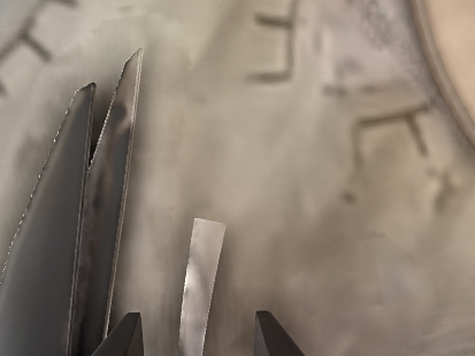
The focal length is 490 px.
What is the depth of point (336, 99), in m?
0.122
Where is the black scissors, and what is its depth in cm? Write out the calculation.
Location: (67, 246)
Endpoints: (12, 241), (114, 270)
Size in pixels = sqrt((114 - 12)**2 + (270 - 241)**2) = 106 px
True size ~ 2.5 cm
Depth = focal length * true size / size in pixels = 490 * 2.5 / 106 = 11.6 cm
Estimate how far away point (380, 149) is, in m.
0.122
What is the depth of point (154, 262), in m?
0.121
